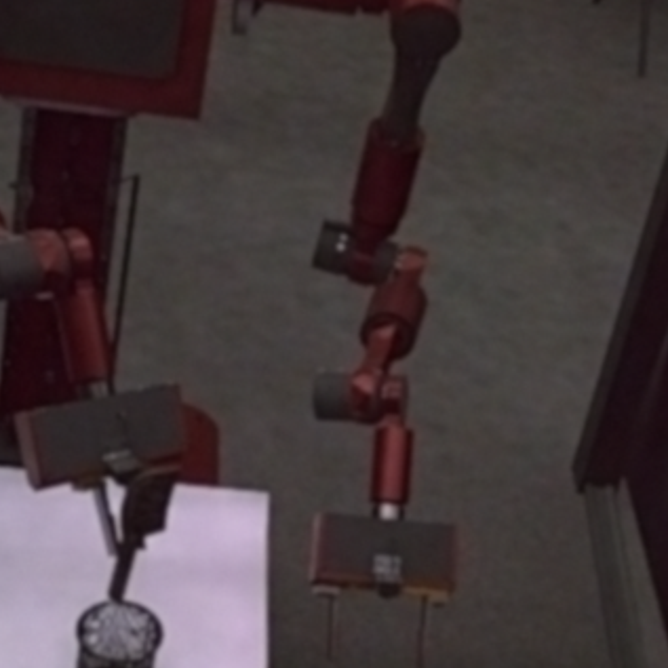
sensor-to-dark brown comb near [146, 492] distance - 1.75 m
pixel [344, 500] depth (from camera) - 3.28 m
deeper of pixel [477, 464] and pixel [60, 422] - pixel [477, 464]
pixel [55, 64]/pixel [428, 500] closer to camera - pixel [55, 64]
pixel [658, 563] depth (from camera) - 3.04 m
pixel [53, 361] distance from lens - 2.63 m
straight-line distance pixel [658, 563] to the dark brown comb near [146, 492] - 1.50 m
